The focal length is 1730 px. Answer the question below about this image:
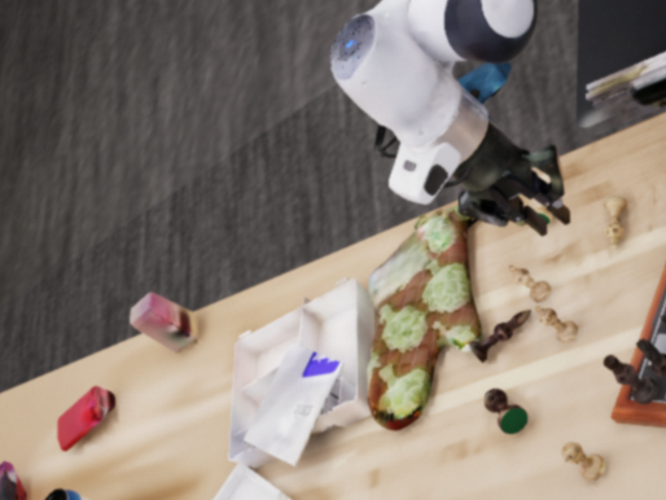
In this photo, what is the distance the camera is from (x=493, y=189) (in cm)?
189.6

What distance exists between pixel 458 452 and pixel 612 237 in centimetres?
32.1

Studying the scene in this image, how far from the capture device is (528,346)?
211.1 cm

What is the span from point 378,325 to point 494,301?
17.1cm

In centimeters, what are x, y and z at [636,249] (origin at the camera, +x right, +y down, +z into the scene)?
(36.5, -0.1, 206.9)

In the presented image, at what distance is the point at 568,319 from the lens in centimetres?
208.7

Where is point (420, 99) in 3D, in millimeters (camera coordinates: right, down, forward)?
(90, -155, 1776)

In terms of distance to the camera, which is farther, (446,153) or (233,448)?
(233,448)

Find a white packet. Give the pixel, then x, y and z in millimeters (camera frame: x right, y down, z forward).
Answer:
(296,376), at (-49, 169, 2313)

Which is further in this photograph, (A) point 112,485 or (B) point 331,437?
(A) point 112,485

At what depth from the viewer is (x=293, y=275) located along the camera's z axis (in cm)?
251.9

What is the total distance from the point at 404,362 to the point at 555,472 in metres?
0.304

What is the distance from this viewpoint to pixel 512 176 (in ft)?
6.184

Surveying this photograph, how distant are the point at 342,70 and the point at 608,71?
2.690 ft

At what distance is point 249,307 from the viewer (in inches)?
100.51

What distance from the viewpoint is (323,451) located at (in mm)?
2272

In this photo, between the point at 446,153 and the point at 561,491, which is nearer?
the point at 446,153

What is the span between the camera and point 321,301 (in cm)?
238.0
